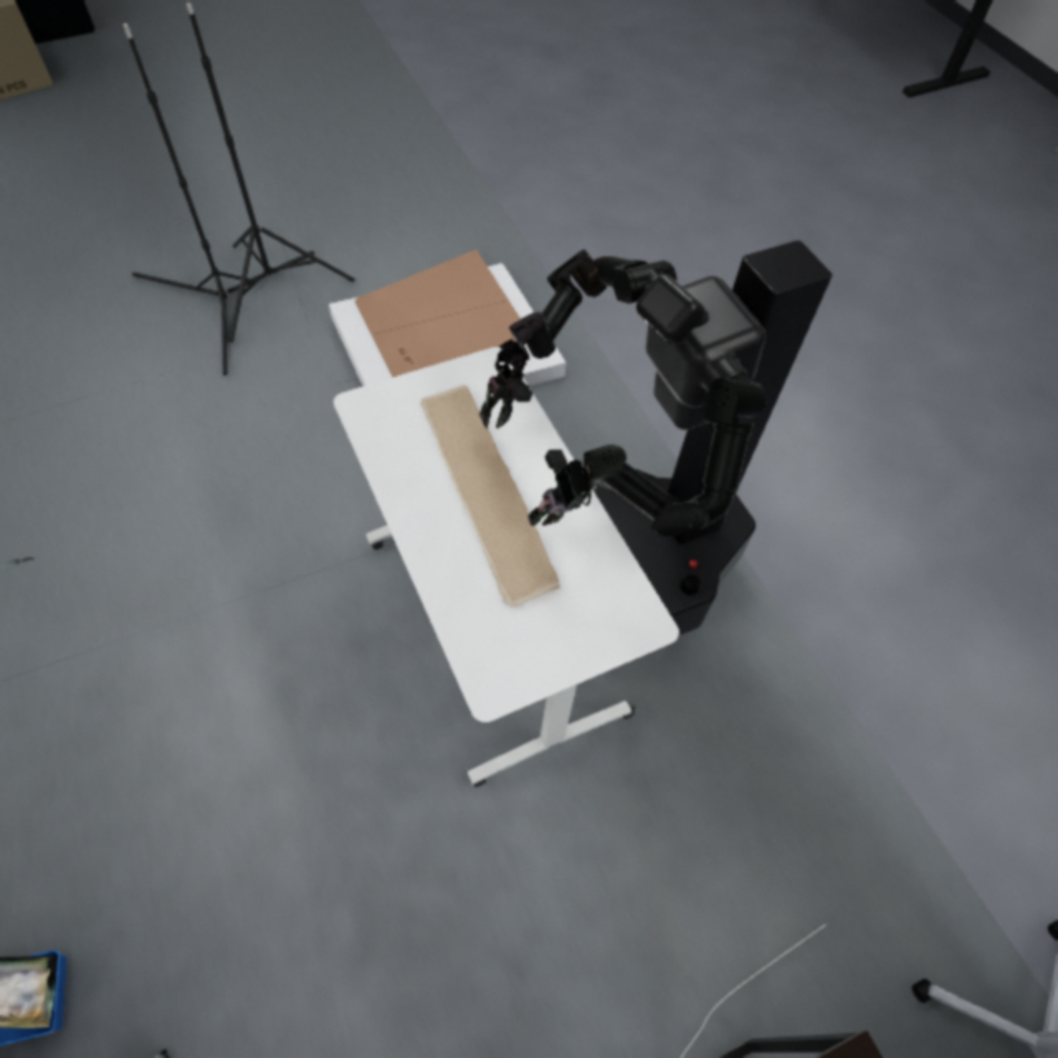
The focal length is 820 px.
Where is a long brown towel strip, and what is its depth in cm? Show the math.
Location: (448, 410)
Endpoints: (464, 504), (515, 483)
Size in pixels = √((515 - 464)² + (504 - 483)²) = 55 px
True size ≈ 16.5 cm
Distance from the camera = focal length · true size / size in pixels = 820 · 16.5 / 55 = 246.0 cm
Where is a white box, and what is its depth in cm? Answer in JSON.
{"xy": [351, 314], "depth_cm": 380.6}
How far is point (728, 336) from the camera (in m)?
1.986
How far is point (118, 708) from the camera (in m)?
2.870
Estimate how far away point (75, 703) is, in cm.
287.5
